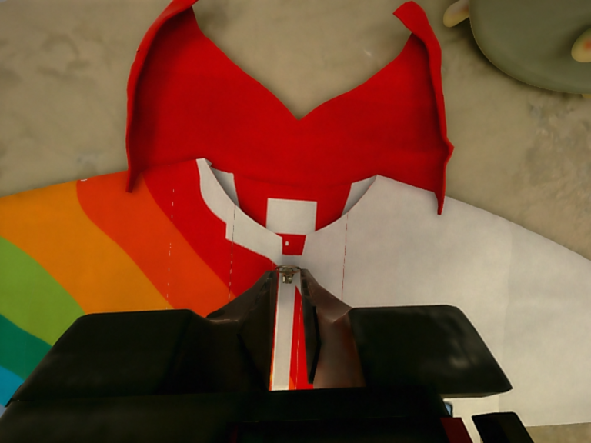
depth of the surface at [447, 178]: 0.187m.
viewer distance to the surface at [335, 144]: 0.165m.
camera depth of the surface at [285, 234]: 0.168m.
camera-to-surface at [391, 327] distance: 0.033m.
the surface at [45, 319] z distance from camera: 0.152m.
